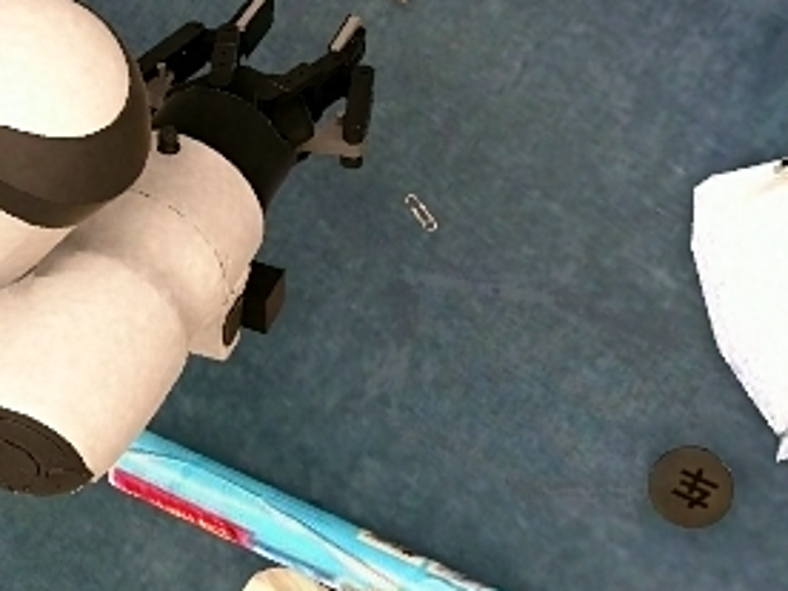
The physical width of the dark round disc comes out to 5.2 cm.
Relative to the camera, the dark round disc sits at a depth of 92.7 cm.
